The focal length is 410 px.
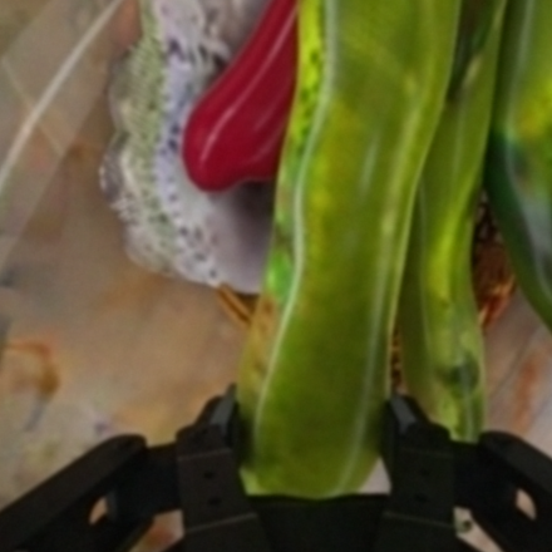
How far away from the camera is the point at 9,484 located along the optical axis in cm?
25.5

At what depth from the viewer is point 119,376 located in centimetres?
24.9

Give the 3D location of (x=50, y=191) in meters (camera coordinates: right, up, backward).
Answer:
(-0.106, 0.034, -0.218)

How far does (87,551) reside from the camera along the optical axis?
0.082m

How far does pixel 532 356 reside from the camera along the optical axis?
0.750 ft

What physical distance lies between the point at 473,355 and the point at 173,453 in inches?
4.99

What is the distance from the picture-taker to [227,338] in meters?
0.243

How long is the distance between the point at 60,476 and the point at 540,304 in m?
0.172

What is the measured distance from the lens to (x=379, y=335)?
12.1 cm

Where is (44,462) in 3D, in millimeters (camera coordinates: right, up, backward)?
(-144, -124, -254)

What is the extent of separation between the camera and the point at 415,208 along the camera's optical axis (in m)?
0.160

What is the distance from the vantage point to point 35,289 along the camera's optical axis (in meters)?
0.229

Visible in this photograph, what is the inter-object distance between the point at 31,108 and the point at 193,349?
0.135m

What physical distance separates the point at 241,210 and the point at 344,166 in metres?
0.105

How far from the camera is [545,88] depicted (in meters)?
0.149

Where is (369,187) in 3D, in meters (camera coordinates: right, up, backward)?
(0.027, 0.021, -0.115)
